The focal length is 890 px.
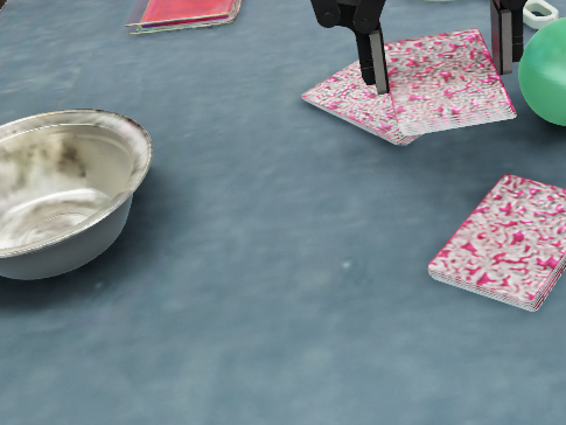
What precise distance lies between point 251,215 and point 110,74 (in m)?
0.228

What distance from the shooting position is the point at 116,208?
470 millimetres

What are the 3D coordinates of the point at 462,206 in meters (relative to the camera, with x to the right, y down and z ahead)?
(0.100, -0.004, 0.487)

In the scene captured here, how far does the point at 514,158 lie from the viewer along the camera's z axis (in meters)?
0.513

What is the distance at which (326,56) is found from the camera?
0.649 metres

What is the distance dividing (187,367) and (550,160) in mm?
237

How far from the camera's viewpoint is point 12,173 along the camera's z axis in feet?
1.832

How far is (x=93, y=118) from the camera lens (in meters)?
0.551

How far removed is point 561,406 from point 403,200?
0.169 metres

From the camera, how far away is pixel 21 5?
0.821 meters

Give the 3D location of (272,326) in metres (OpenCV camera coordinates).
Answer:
(-0.005, 0.057, 0.443)

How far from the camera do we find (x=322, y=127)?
57.6 cm

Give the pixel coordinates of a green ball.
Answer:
(557, 82)

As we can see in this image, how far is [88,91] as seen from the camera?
67.2 cm

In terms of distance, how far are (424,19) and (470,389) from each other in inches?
14.15
